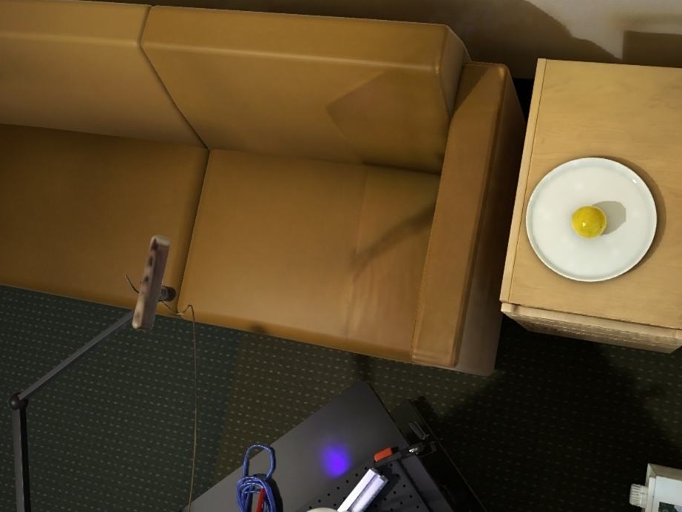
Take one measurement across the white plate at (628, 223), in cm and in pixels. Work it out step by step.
True span ≈ 26.7 cm
Edge pixels: (525, 219), (656, 219)
Span in pixels = 656 − 525 = 131 px
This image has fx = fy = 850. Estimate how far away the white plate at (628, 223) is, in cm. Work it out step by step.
Depth = focal length × true span ÷ span in pixels = 850 × 26.7 ÷ 131 = 173.2 cm
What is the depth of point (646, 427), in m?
2.395
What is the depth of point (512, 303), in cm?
186.8
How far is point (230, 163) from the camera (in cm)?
240.2
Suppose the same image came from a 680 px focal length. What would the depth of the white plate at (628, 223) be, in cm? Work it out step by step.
Depth = focal length × true span ÷ span in pixels = 680 × 26.7 ÷ 131 = 138.6 cm
